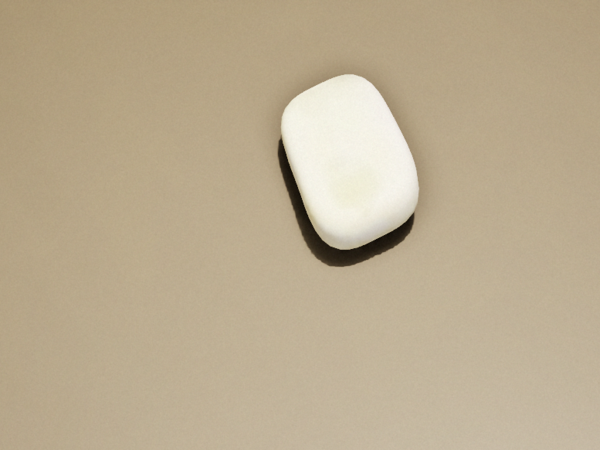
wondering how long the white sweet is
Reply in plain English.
Estimated 2.6cm.

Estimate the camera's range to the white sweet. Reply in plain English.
Around 43.7cm.

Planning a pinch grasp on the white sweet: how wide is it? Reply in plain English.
Something like 1.8cm.

